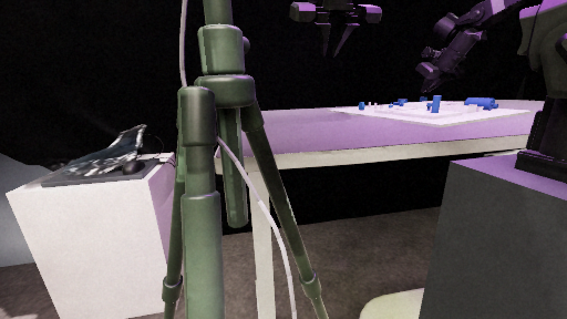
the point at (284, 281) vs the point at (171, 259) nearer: The point at (171, 259).
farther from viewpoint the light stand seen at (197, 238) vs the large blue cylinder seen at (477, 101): The large blue cylinder.
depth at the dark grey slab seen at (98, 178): 82 centimeters.
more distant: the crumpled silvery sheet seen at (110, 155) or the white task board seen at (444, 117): The crumpled silvery sheet.
